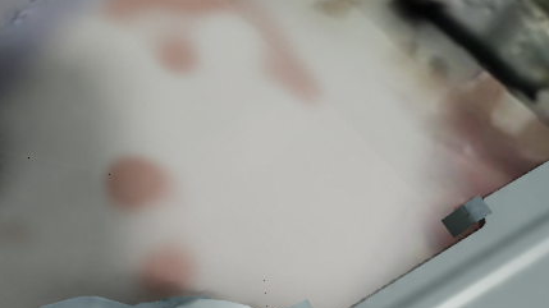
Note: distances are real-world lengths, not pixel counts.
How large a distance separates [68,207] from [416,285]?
52 millimetres

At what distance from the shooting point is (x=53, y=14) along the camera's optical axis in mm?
139

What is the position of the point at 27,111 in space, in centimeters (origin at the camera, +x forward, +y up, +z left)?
(13.1, 0.7, 3.8)

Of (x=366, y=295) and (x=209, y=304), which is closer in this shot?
(x=209, y=304)

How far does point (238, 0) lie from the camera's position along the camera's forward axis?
14.2 cm

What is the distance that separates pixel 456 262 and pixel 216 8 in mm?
57

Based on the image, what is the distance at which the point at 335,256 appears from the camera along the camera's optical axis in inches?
4.80

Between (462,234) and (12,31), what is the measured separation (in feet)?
0.26

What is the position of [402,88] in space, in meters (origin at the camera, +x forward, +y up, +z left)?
(0.135, 0.010, -0.020)

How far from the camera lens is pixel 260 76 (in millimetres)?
135

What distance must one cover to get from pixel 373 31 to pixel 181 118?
0.04 m

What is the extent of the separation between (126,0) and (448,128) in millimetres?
57

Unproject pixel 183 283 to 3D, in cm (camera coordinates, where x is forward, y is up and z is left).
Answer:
(11.9, -1.8, 1.3)

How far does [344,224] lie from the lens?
0.12 meters

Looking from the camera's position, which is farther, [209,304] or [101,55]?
[101,55]

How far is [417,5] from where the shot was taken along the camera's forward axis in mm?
142

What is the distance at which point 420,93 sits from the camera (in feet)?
0.44

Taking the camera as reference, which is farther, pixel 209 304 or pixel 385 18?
pixel 385 18

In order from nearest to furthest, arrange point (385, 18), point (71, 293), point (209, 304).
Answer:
point (209, 304) → point (71, 293) → point (385, 18)

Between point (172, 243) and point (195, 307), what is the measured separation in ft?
0.12

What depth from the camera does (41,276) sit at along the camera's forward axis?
119 millimetres

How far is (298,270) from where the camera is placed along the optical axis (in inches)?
4.75

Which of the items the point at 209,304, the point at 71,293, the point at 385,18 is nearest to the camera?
the point at 209,304
